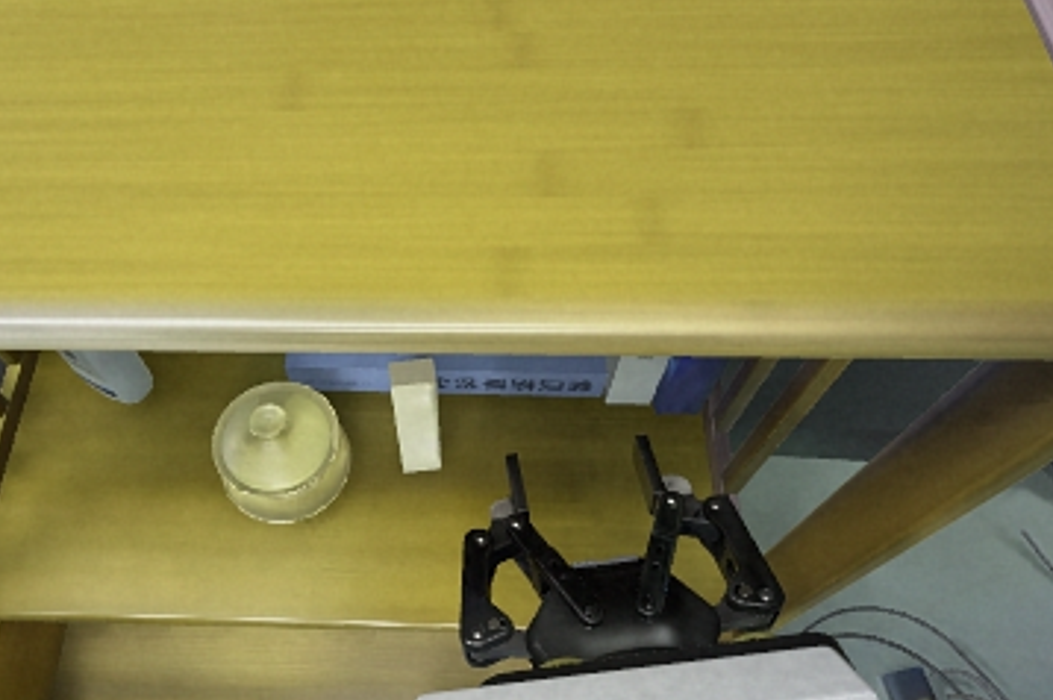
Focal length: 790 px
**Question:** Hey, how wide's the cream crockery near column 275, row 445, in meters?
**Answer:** 0.078

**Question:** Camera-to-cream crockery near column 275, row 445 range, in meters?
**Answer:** 0.555

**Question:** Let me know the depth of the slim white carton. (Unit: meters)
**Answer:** 0.530

